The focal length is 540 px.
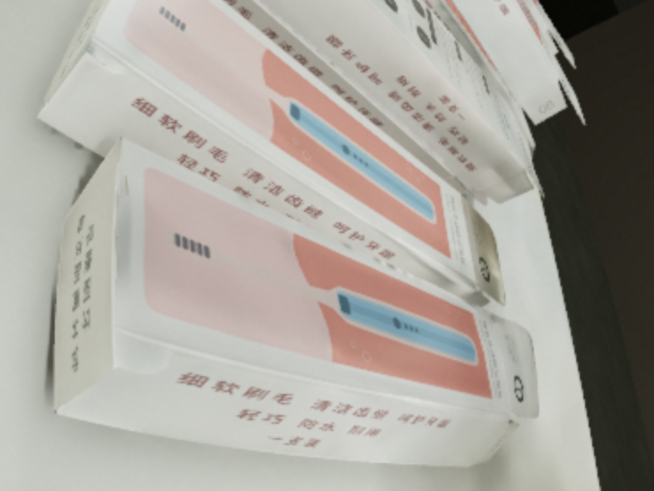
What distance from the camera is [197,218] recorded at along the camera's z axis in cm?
11.6

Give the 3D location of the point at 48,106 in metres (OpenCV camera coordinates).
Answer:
(-0.069, -0.031, 0.117)

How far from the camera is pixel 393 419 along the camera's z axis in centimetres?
14.8

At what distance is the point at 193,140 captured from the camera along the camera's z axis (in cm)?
13.4

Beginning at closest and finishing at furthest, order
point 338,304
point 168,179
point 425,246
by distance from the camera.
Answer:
point 168,179, point 338,304, point 425,246

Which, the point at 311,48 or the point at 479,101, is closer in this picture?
the point at 311,48

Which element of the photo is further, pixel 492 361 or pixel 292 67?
pixel 492 361

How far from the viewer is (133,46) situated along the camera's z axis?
4.54 inches

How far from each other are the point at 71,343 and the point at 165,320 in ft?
0.07

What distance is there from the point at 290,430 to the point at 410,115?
14.2 centimetres

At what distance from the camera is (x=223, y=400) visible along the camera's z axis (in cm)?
10.8

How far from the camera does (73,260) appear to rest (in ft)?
0.35

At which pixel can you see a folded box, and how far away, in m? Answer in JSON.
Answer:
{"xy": [165, 313], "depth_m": 0.094}

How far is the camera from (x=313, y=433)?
13.2 centimetres

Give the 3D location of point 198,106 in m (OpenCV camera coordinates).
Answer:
(-0.032, -0.033, 0.128)

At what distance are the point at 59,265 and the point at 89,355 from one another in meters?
0.04

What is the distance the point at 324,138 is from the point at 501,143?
4.04 inches

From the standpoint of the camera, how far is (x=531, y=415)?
8.73 inches
